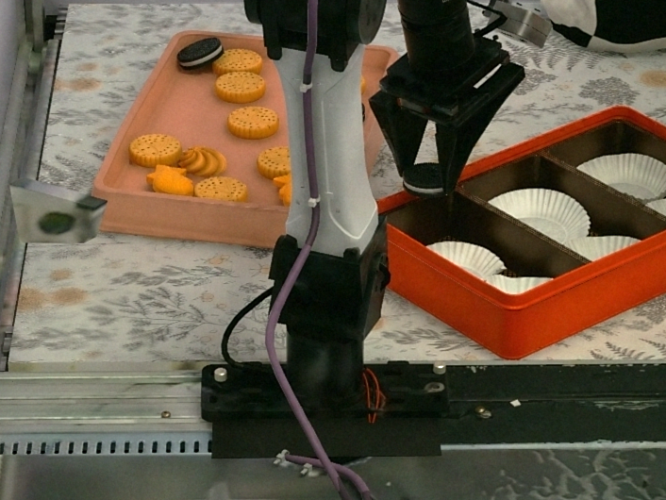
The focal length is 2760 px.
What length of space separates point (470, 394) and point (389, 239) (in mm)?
187

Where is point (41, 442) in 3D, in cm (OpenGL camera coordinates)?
(-23.2, -15.3, -220.0)

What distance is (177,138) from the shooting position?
8.544 feet

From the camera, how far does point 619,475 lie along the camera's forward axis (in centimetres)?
214.8

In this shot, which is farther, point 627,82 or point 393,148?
point 627,82

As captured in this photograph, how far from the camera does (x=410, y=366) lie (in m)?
2.270

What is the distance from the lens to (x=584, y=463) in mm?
2162

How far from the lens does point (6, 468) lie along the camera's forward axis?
7.075 ft

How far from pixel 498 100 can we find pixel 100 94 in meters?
0.517

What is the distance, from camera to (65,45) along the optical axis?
2.820 m

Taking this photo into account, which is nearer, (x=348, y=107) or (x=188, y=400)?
(x=348, y=107)

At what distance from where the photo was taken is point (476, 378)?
2.274 m

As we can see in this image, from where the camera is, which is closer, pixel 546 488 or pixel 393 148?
pixel 546 488

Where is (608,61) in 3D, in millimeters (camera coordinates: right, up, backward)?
(279, 190, -2789)

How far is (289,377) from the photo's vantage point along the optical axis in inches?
87.58

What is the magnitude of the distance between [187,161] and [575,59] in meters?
0.470

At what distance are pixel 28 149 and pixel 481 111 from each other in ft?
1.817
